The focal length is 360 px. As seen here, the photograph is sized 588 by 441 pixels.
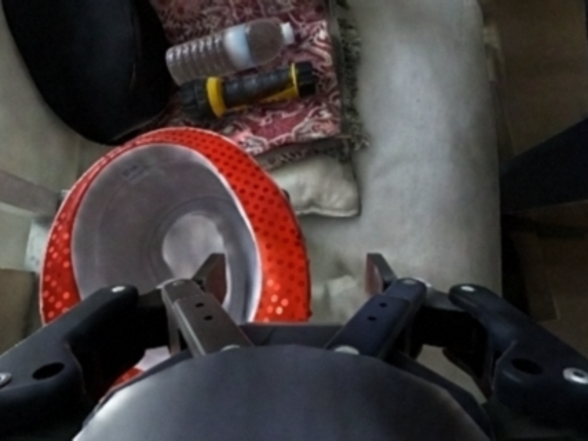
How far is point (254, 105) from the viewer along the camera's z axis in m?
0.55

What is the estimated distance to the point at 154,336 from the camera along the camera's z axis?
12.4cm

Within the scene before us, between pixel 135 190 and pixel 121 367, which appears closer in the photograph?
pixel 121 367

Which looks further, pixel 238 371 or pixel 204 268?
pixel 204 268

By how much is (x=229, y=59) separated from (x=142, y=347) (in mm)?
504

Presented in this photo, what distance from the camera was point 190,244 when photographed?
13.82 inches

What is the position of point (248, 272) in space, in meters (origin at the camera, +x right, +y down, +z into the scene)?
(-0.044, 0.050, 0.349)

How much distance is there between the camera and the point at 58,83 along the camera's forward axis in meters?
0.50

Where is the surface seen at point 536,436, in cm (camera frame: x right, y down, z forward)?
(5.0, 4.4, 7.2)

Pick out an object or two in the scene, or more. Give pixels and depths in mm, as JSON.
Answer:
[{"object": "clear plastic bottle", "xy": [215, 50], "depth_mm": 532}]

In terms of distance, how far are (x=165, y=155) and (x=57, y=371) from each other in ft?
0.88

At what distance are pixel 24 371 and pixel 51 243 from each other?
26.9 centimetres

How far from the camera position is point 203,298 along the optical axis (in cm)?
10.7

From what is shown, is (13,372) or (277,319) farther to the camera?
(277,319)

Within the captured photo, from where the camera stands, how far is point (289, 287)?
252mm

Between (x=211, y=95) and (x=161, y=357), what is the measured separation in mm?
383

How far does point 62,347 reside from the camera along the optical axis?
89 mm

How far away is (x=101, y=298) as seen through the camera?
11.6 cm
